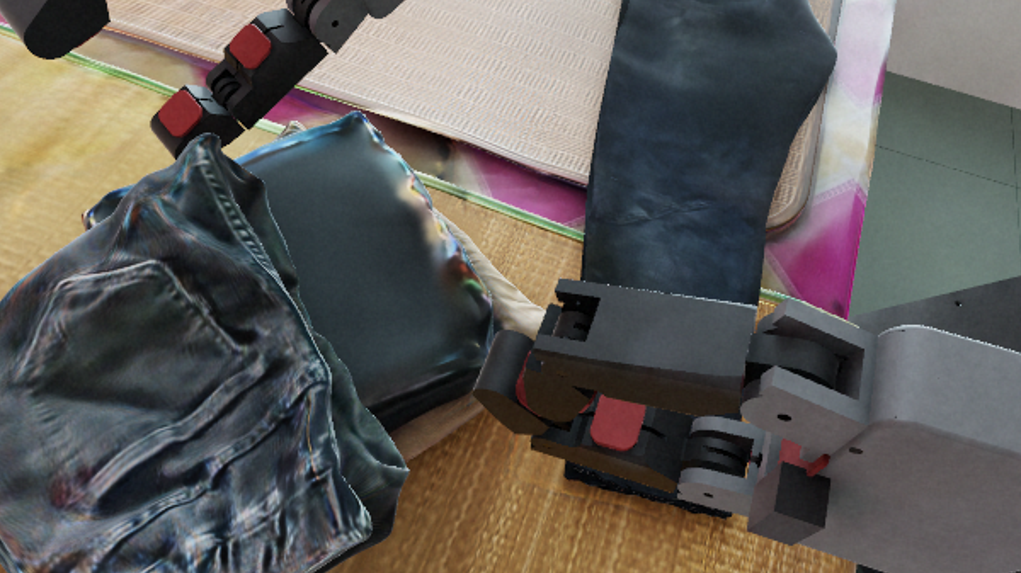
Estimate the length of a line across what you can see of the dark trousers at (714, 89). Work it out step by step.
True size ≈ 24.9 cm
Edge pixels: (607, 70), (813, 107)
Size in pixels = √((813 - 607)² + (107 - 70)²) = 209 px
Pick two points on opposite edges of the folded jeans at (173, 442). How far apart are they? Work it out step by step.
True size ≈ 24.8 cm
Edge pixels: (5, 570), (318, 334)
Size in pixels = √((318 - 5)² + (570 - 334)²) = 392 px
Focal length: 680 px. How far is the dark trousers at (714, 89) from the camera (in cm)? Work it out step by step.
Distance from the camera = focal length · true size / size in pixels = 680 · 24.9 / 209 = 81.0 cm
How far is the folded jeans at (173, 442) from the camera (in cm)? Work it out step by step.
Distance from the camera = focal length · true size / size in pixels = 680 · 24.8 / 392 = 43.0 cm
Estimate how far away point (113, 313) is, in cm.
46.5
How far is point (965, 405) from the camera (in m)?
0.246
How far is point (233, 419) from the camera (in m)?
0.438
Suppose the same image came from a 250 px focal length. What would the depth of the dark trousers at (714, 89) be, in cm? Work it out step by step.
Distance from the camera = focal length · true size / size in pixels = 250 · 24.9 / 209 = 29.8 cm
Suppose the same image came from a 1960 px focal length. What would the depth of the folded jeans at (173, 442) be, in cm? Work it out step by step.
Distance from the camera = focal length · true size / size in pixels = 1960 · 24.8 / 392 = 124.0 cm
